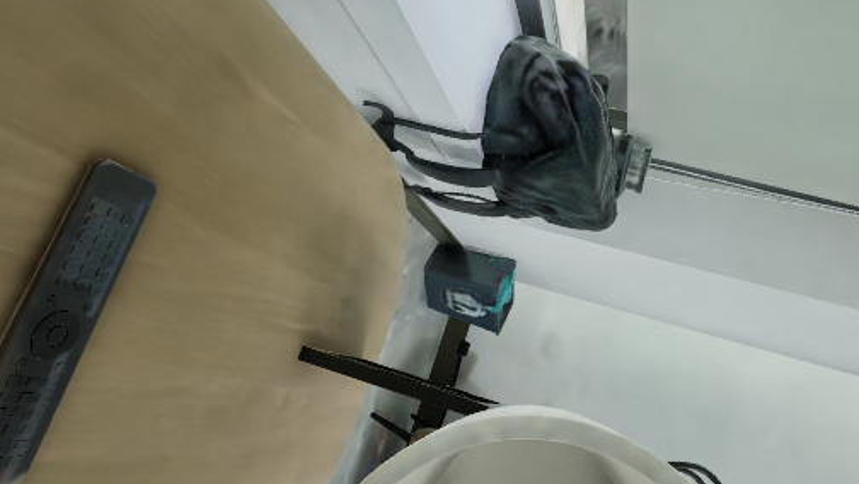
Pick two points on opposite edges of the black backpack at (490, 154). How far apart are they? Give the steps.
True size: about 36.1 cm
Opposite edges: (482, 216), (506, 44)
Size in the image = sqrt((506 - 482)^2 + (216 - 44)^2) = 174 px
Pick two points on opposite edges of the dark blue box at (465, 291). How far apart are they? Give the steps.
True size: about 26.9 cm
Opposite edges: (455, 318), (481, 252)
Size in the image = sqrt((481 - 455)^2 + (318 - 252)^2) = 71 px
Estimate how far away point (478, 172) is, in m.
1.172
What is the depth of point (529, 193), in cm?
118.1
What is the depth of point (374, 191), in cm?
68.9
